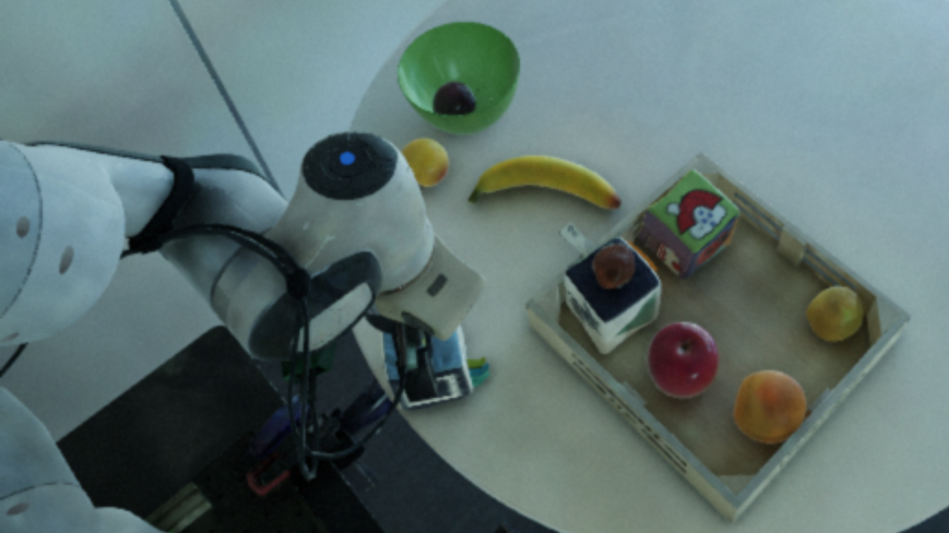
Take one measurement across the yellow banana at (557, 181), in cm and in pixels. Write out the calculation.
True span ≈ 15.4 cm
Edge pixels: (479, 179), (606, 183)
Apparent span = √((606 - 479)² + (183 - 179)²) = 127 px
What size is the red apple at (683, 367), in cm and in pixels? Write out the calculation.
True span ≈ 7.6 cm
Edge pixels: (683, 322), (683, 397)
Apparent span = 397 - 322 = 75 px
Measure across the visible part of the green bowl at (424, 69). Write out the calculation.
True span ≈ 15.0 cm
Edge pixels: (398, 78), (517, 78)
Apparent span = 517 - 398 = 119 px
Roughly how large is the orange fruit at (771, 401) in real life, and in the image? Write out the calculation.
True span ≈ 7.2 cm
Edge pixels: (758, 442), (781, 372)
Apparent span = √((781 - 758)² + (442 - 372)²) = 74 px
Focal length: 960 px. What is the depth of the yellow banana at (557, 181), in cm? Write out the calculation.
Distance from the camera = focal length · true span / apparent span = 960 · 15.4 / 127 = 116.4 cm
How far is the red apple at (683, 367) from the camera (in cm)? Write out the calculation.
Distance from the camera = focal length · true span / apparent span = 960 · 7.6 / 75 = 97.3 cm
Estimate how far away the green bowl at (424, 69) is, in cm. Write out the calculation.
Distance from the camera = focal length · true span / apparent span = 960 · 15.0 / 119 = 121.0 cm
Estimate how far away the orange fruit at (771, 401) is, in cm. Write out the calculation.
Distance from the camera = focal length · true span / apparent span = 960 · 7.2 / 74 = 93.4 cm
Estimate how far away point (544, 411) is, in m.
1.02
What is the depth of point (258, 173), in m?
0.78
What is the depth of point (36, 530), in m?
0.62
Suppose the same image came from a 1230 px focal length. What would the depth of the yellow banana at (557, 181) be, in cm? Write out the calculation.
Distance from the camera = focal length · true span / apparent span = 1230 · 15.4 / 127 = 149.1 cm
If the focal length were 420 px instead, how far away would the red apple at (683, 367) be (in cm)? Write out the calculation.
Distance from the camera = focal length · true span / apparent span = 420 · 7.6 / 75 = 42.6 cm
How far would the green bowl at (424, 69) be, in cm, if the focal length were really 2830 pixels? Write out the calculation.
Distance from the camera = focal length · true span / apparent span = 2830 · 15.0 / 119 = 356.7 cm
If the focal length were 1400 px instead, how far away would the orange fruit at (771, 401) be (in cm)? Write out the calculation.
Distance from the camera = focal length · true span / apparent span = 1400 · 7.2 / 74 = 136.2 cm
